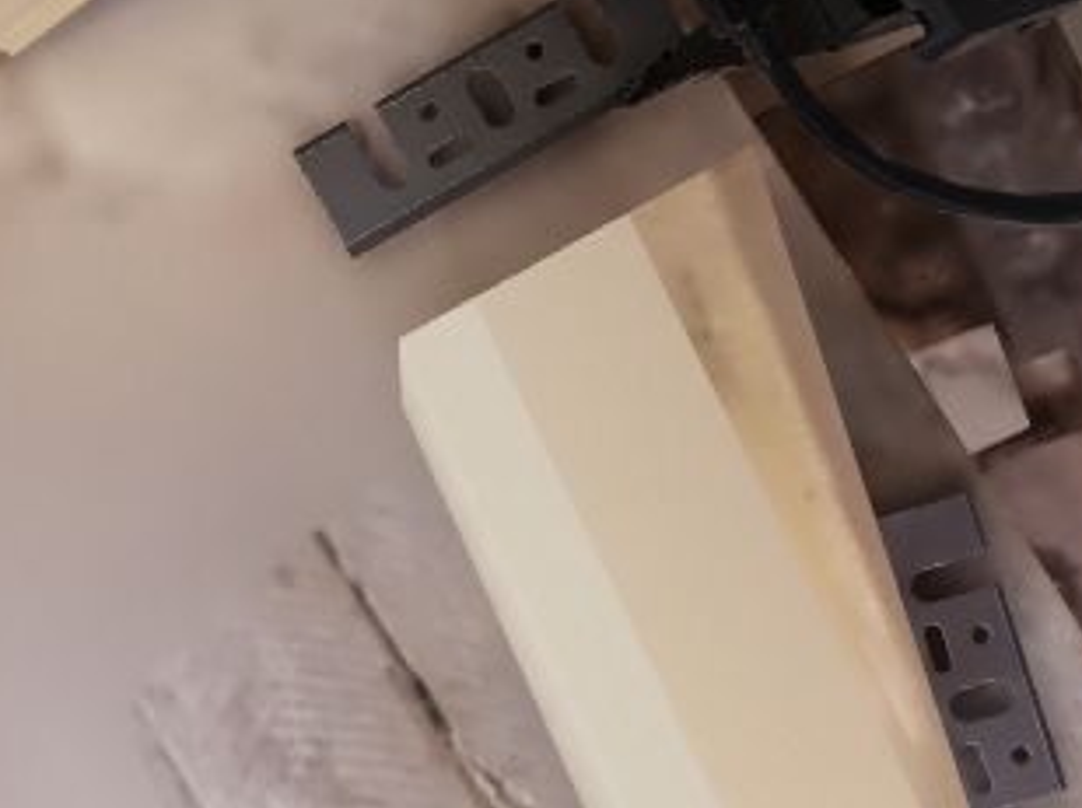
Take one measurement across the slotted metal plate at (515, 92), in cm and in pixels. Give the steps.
Real size ≈ 9.3 cm
Endpoints: (322, 205), (668, 5)
Apparent size = √((668 − 322)² + (205 − 5)²) = 400 px
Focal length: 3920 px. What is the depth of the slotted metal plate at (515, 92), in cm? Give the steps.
Distance = focal length × real size ÷ apparent size = 3920 × 9.3 ÷ 400 = 91.1 cm
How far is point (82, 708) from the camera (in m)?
0.90
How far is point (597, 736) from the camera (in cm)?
69.9
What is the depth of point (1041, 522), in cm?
113.5
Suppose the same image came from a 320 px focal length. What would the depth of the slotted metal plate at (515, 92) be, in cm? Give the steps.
Distance = focal length × real size ÷ apparent size = 320 × 9.3 ÷ 400 = 7.4 cm
